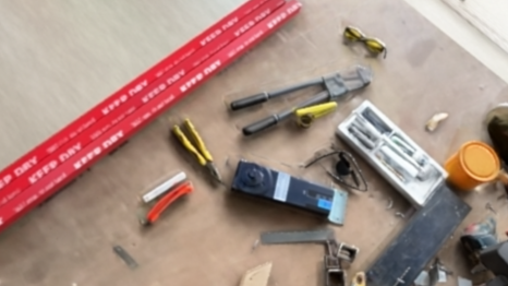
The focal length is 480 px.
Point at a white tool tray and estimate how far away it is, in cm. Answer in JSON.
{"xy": [411, 194], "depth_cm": 139.6}
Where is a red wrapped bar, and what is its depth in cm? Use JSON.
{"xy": [237, 49], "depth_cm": 149.7}
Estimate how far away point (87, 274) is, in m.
1.212
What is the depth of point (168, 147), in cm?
137.9
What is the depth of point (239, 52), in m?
1.510
